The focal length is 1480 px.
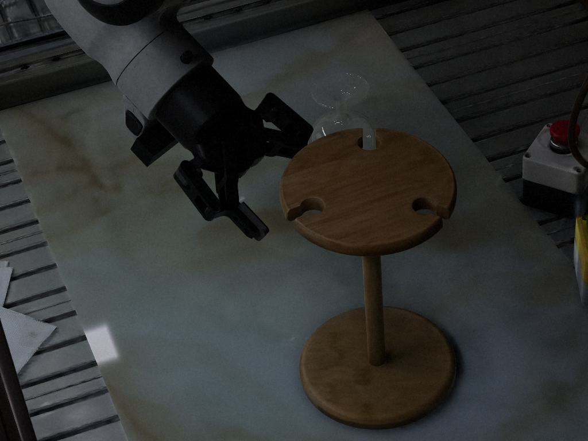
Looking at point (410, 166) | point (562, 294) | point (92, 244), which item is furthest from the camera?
point (92, 244)

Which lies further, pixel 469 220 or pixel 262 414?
pixel 469 220

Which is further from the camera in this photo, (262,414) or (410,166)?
(262,414)

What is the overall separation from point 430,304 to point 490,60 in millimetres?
434

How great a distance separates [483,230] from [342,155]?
1.088 feet

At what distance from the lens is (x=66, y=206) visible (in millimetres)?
1704

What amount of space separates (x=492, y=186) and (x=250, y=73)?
37.0cm

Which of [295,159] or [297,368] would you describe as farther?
[297,368]

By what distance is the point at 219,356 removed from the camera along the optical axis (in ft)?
4.971

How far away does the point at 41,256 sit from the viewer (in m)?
1.646

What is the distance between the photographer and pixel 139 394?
58.44 inches

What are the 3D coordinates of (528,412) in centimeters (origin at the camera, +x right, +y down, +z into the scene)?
(22.7, 18.6, 143.1)

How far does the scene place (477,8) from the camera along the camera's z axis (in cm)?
194.1

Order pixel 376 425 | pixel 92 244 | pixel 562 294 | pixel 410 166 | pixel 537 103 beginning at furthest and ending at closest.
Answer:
pixel 537 103 → pixel 92 244 → pixel 562 294 → pixel 376 425 → pixel 410 166

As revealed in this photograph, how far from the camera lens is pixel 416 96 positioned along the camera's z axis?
180.9 centimetres

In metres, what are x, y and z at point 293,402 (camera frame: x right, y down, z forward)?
(0.000, 0.181, 1.462)

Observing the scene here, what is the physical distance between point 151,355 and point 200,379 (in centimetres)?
6.4

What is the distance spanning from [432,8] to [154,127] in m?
0.593

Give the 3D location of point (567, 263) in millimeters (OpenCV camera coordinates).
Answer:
(292, 46, 1578)

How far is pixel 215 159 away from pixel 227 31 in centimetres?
51.4

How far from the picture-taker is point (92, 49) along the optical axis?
143.1cm

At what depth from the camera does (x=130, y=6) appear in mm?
1311

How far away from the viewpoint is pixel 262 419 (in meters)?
1.449
